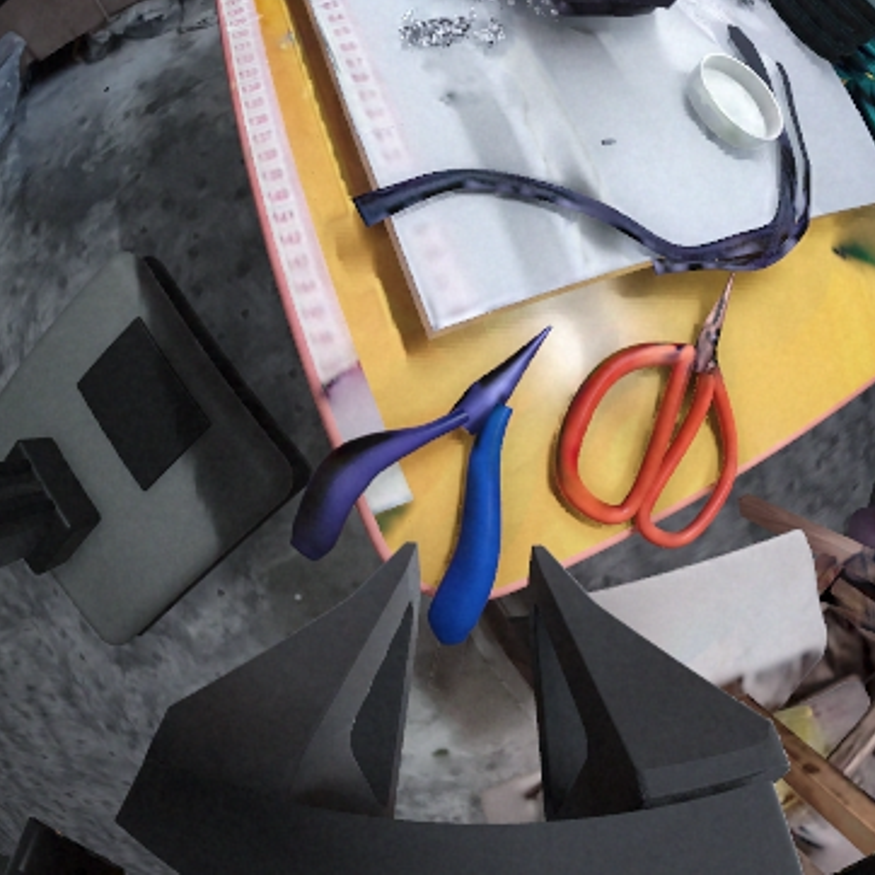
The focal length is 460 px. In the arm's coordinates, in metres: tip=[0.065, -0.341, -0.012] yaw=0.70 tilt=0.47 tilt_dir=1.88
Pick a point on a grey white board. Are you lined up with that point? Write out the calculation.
Grey white board: pixel (583, 85)
Going straight down, the gripper lands at: (448, 516)
Gap right in the picture ≈ 0.051 m
Gap up in the picture ≈ 0.174 m
Picture right, in the arm's axes = (cos(yaw), sin(yaw)) = (cos(0.70), sin(0.70)) = (0.765, 0.644)
Picture up, in the arm's axes = (-sin(yaw), cos(yaw)) = (-0.644, 0.765)
Move = gap right * picture right + gap up * picture up = 0.051 * (0.765, 0.644) + 0.174 * (-0.644, 0.765) = (-0.073, 0.166) m
Goal = tip + move = (0.065, -0.341) + (-0.073, 0.166) = (-0.008, -0.175) m
Length of the move = sqrt((-0.073)^2 + 0.166^2) = 0.181 m
Lined up (within 0.02 m)? 0.181 >= 0.02, so no
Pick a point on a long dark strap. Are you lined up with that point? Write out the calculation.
Long dark strap: pixel (409, 189)
Going straight down, the gripper lands at: (448, 516)
Gap right in the picture ≈ -0.017 m
Gap up in the picture ≈ 0.111 m
Picture right, in the arm's axes = (cos(yaw), sin(yaw)) = (cos(0.70), sin(0.70)) = (0.765, 0.644)
Picture up, in the arm's axes = (-sin(yaw), cos(yaw)) = (-0.644, 0.765)
Move = gap right * picture right + gap up * picture up = -0.017 * (0.765, 0.644) + 0.111 * (-0.644, 0.765) = (-0.084, 0.074) m
Goal = tip + move = (0.065, -0.341) + (-0.084, 0.074) = (-0.019, -0.267) m
Length of the move = sqrt((-0.084)^2 + 0.074^2) = 0.112 m
Lined up (within 0.02 m)? 0.112 >= 0.02, so no
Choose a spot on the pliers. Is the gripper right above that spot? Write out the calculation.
Pliers: pixel (354, 467)
Going straight down, the gripper lands at: (448, 516)
Gap right in the picture ≈ -0.033 m
Gap up in the picture ≈ 0.020 m
Picture right, in the arm's axes = (cos(yaw), sin(yaw)) = (cos(0.70), sin(0.70)) = (0.765, 0.644)
Picture up, in the arm's axes = (-sin(yaw), cos(yaw)) = (-0.644, 0.765)
Move = gap right * picture right + gap up * picture up = -0.033 * (0.765, 0.644) + 0.020 * (-0.644, 0.765) = (-0.038, -0.006) m
Goal = tip + move = (0.065, -0.341) + (-0.038, -0.006) = (0.027, -0.347) m
Length of the move = sqrt((-0.038)^2 + (-0.006)^2) = 0.038 m
Lined up (within 0.02 m)? 0.038 >= 0.02, so no
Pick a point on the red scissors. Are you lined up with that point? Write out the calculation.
Red scissors: pixel (634, 361)
Going straight down, the gripper lands at: (448, 516)
Gap right in the picture ≈ 0.068 m
Gap up in the picture ≈ 0.058 m
Picture right, in the arm's axes = (cos(yaw), sin(yaw)) = (cos(0.70), sin(0.70)) = (0.765, 0.644)
Picture up, in the arm's axes = (-sin(yaw), cos(yaw)) = (-0.644, 0.765)
Move = gap right * picture right + gap up * picture up = 0.068 * (0.765, 0.644) + 0.058 * (-0.644, 0.765) = (0.015, 0.088) m
Goal = tip + move = (0.065, -0.341) + (0.015, 0.088) = (0.080, -0.253) m
Length of the move = sqrt(0.015^2 + 0.088^2) = 0.089 m
Lined up (within 0.02 m)? 0.089 >= 0.02, so no
